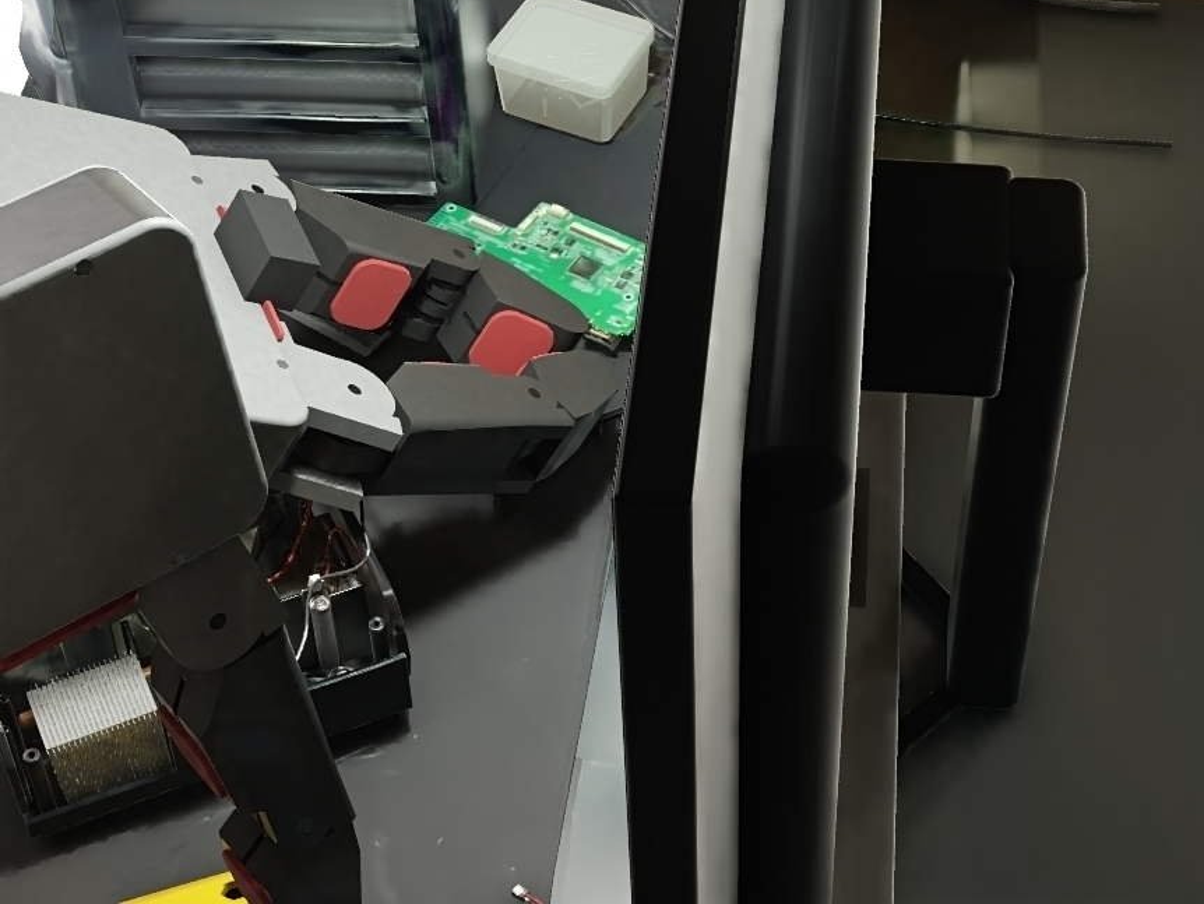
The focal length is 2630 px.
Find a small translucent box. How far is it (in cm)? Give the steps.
Position in the image: (597, 76)
Edge pixels: (492, 41), (646, 88)
Span in pixels = √((646 − 492)² + (88 − 41)²) = 161 px
True span ≈ 8.3 cm
Distance from the camera = focal length × true span ÷ span in pixels = 2630 × 8.3 ÷ 161 = 135.6 cm
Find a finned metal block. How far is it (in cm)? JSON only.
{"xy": [98, 709], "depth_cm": 99.1}
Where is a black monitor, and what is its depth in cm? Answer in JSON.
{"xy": [746, 505], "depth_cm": 67.1}
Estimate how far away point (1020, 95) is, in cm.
131.8
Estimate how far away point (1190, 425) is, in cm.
116.9
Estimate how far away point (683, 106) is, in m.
0.54
